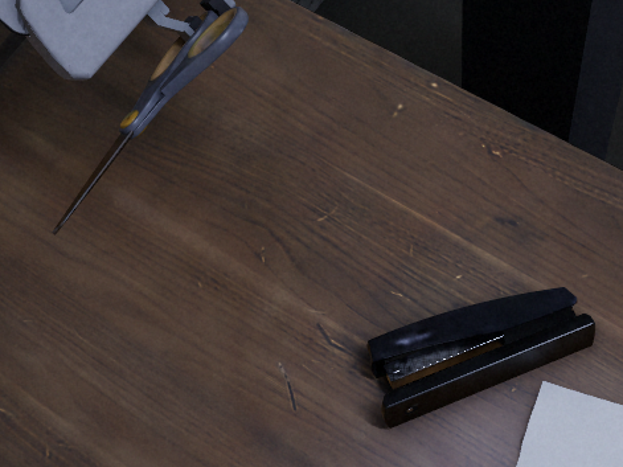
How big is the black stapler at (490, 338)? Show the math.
Actual size ~ 13.6 cm
Endpoints: (388, 380), (572, 306)
Apparent size = sqrt((572 - 388)**2 + (380 - 306)**2) = 198 px
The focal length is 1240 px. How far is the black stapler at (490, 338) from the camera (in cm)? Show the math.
Depth = focal length * actual size / apparent size = 1240 * 13.6 / 198 = 85.2 cm
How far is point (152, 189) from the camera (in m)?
0.986
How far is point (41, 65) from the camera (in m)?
1.054
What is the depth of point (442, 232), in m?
0.926
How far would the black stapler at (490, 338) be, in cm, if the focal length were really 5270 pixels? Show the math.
Depth = focal length * actual size / apparent size = 5270 * 13.6 / 198 = 362.0 cm
